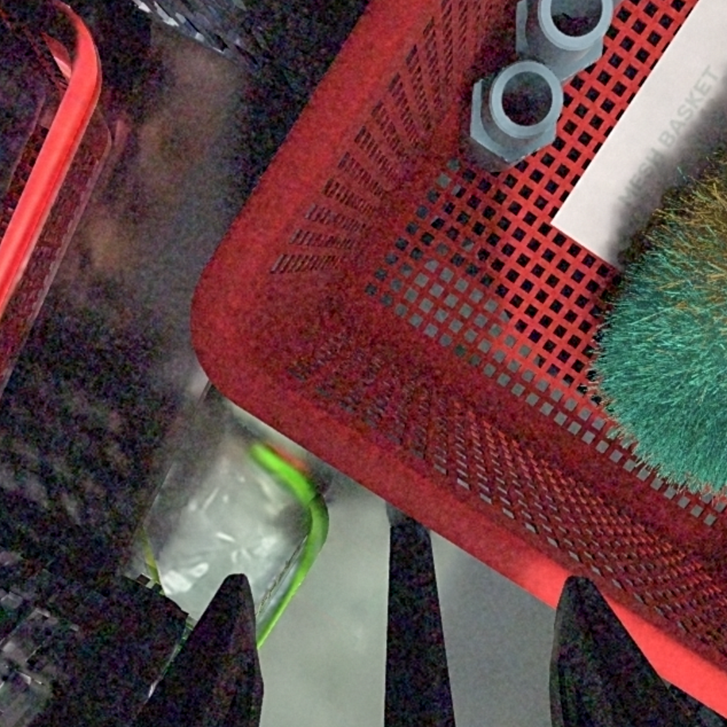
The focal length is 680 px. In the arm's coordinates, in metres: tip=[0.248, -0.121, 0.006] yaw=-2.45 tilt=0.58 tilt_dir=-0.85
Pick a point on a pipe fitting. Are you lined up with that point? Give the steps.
Pipe fitting: at (506, 140)
Going straight down, the gripper lands at: (401, 487)
Offset right in the picture ≈ 0.038 m
Offset up in the picture ≈ 0.107 m
Picture right, in the arm's axes = (cos(yaw), sin(yaw)) = (cos(-2.45), sin(-2.45)) = (-0.770, -0.638)
Picture up, in the arm's axes = (-sin(yaw), cos(yaw)) = (0.638, -0.770)
Move = offset right · picture right + offset up · picture up = 0.038 · (-0.770, -0.638) + 0.107 · (0.638, -0.770) = (0.039, -0.107) m
New position = tip + move = (0.248, -0.121) + (0.039, -0.107) = (0.287, -0.228) m
Length of the move = √(0.039² + (-0.107)²) = 0.114 m
Lined up (within 0.02 m)? 0.114 ≥ 0.02, so no
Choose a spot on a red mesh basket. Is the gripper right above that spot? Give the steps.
Red mesh basket: at (672, 127)
Going straight down, the gripper lands at: (401, 487)
Offset right in the picture ≈ 0.116 m
Offset up in the picture ≈ 0.122 m
Picture right, in the arm's axes = (cos(yaw), sin(yaw)) = (cos(-2.45), sin(-2.45)) = (-0.770, -0.638)
Picture up, in the arm's axes = (-sin(yaw), cos(yaw)) = (0.638, -0.770)
Move = offset right · picture right + offset up · picture up = 0.116 · (-0.770, -0.638) + 0.122 · (0.638, -0.770) = (-0.011, -0.168) m
New position = tip + move = (0.248, -0.121) + (-0.011, -0.168) = (0.237, -0.289) m
Length of the move = √((-0.011)² + (-0.168)²) = 0.168 m
Lined up (within 0.02 m)? 0.168 ≥ 0.02, so no
